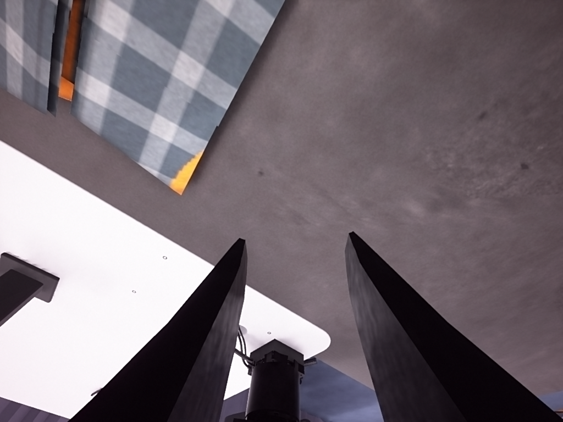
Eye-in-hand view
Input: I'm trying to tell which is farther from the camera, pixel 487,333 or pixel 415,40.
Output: pixel 487,333
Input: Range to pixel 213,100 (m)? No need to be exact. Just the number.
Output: 0.14
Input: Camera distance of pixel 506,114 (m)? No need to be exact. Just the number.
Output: 0.15
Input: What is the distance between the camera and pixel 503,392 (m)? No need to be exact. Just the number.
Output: 0.04
